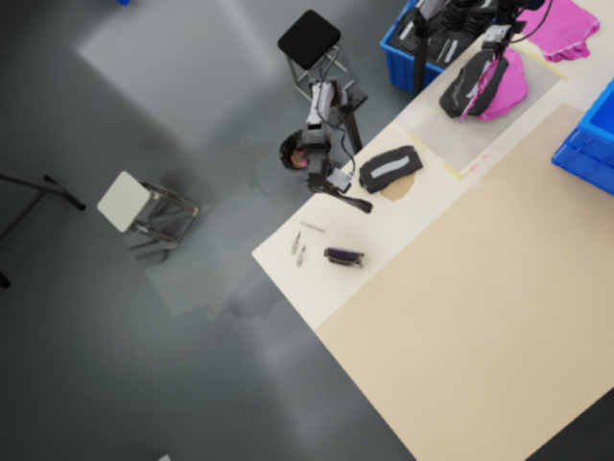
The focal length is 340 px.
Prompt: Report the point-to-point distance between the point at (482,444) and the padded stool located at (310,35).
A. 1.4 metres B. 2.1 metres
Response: B

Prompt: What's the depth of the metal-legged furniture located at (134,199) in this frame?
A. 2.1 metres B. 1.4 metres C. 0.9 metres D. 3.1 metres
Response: A

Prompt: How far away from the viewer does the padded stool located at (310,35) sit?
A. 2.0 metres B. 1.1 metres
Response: A

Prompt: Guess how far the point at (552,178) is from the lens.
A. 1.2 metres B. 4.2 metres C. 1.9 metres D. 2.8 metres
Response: A

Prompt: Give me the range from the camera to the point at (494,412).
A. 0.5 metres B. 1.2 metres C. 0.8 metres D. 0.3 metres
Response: B

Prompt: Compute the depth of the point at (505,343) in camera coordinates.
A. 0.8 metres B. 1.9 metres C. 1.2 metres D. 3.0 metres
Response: C

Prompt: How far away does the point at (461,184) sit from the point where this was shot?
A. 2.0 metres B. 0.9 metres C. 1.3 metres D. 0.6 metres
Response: C

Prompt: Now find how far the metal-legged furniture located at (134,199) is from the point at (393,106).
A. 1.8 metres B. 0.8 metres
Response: A

